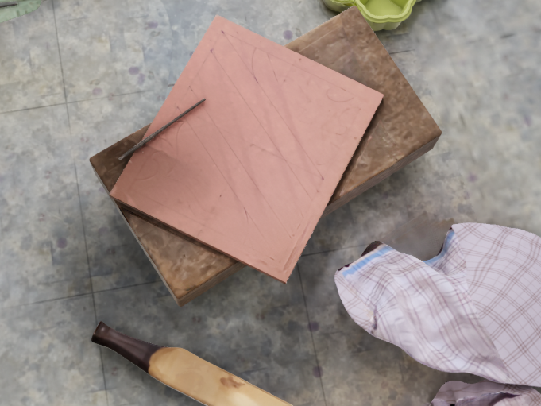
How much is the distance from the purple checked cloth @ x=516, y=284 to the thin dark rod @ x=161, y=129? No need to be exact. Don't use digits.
Two feet.
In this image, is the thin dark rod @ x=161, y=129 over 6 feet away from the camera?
No.
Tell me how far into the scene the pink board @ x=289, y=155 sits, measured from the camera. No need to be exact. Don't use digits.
Four feet.
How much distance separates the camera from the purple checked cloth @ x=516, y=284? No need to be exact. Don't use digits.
Four feet.
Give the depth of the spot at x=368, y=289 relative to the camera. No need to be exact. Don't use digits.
Four feet.
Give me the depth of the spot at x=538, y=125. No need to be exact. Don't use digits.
Five feet.
